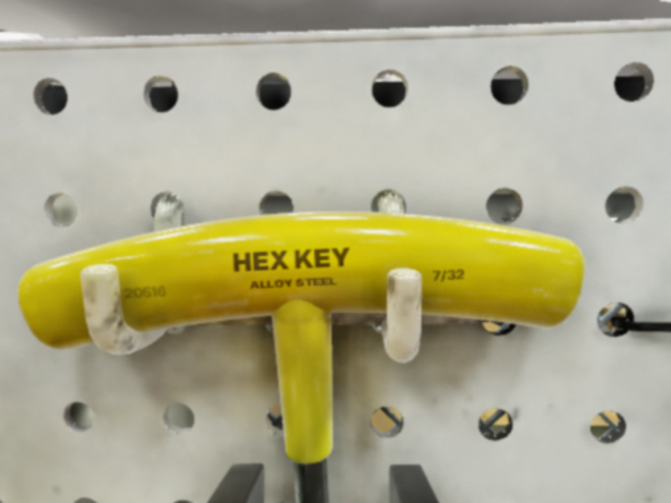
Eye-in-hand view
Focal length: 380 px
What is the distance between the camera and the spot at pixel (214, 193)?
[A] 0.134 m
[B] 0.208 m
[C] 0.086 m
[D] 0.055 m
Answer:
[C] 0.086 m
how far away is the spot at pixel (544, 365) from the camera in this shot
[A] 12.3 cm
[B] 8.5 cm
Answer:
[B] 8.5 cm
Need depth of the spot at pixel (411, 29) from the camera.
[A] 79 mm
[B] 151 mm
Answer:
[A] 79 mm
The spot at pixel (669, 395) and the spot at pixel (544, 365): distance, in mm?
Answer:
28 mm.
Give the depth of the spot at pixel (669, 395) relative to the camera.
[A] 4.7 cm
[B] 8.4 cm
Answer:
[B] 8.4 cm
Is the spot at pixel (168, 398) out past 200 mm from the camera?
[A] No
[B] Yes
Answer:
[A] No
